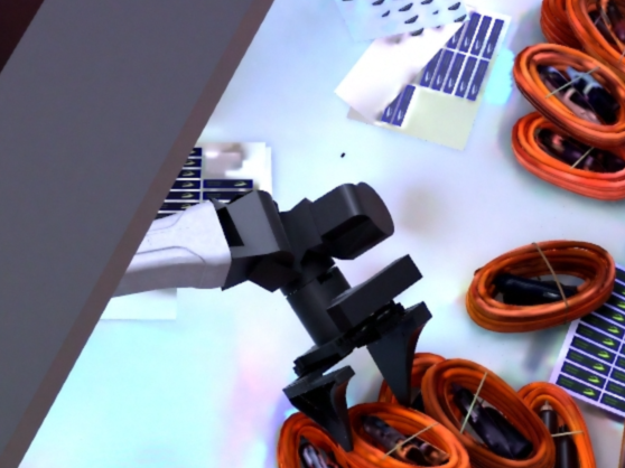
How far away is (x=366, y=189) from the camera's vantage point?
2.28 metres

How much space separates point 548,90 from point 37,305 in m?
1.17

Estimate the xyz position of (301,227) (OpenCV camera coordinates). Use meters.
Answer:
(-0.010, -0.006, 2.263)

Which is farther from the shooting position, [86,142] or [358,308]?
[358,308]

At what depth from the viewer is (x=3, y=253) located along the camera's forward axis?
1.48m

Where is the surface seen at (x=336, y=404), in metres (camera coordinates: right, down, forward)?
(0.022, 0.157, 2.284)

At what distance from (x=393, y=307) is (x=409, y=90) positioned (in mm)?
404

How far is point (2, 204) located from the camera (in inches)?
58.75

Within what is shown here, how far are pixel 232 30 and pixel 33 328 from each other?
23.5 cm

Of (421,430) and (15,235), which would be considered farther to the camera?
(421,430)

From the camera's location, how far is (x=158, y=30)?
1.55m

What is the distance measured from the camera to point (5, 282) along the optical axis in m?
1.47

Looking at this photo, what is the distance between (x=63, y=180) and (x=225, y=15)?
15.2 cm

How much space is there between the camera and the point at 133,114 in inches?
59.86

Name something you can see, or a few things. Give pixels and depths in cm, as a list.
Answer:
- blue label sheet [453,78]: 263.8 cm
- orange cable coil [597,271]: 247.7 cm

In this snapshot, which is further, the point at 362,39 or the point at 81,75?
the point at 362,39

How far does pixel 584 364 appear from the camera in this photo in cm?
247.6

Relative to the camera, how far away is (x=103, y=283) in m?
1.48
